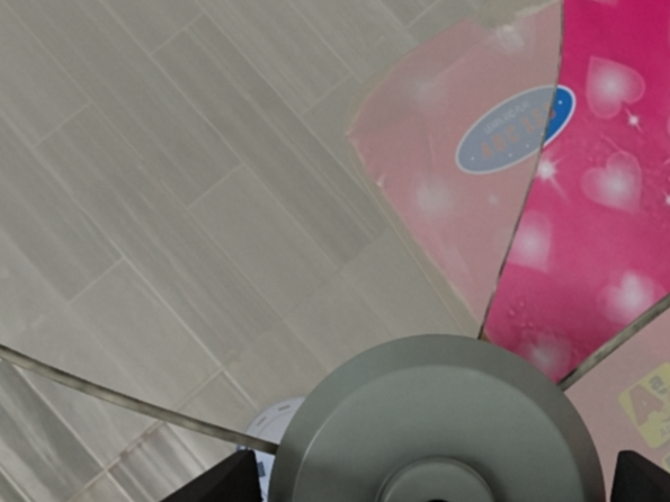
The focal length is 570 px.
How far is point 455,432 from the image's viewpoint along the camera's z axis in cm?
10.5

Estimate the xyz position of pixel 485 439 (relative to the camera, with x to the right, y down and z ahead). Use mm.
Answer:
(29, 36, 103)

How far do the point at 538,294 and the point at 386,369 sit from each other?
13.8cm

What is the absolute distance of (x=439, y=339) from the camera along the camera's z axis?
0.376 feet

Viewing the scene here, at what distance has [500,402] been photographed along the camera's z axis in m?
0.10

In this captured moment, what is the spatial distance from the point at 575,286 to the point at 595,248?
18mm

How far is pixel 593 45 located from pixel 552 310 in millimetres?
117

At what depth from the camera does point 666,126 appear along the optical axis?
229 millimetres

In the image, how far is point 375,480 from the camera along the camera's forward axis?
106mm

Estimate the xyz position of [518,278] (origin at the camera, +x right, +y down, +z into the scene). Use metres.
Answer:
(0.078, 0.012, 0.228)

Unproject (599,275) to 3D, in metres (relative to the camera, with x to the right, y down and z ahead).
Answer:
(0.112, 0.010, 0.223)

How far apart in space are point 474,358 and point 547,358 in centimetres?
13.0

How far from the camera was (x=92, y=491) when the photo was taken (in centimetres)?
53.6

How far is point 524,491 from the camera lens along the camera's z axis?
0.10m

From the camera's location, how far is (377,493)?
0.10m

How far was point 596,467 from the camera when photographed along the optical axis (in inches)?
4.09

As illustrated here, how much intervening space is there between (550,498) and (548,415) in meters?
0.01

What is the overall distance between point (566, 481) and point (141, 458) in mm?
502
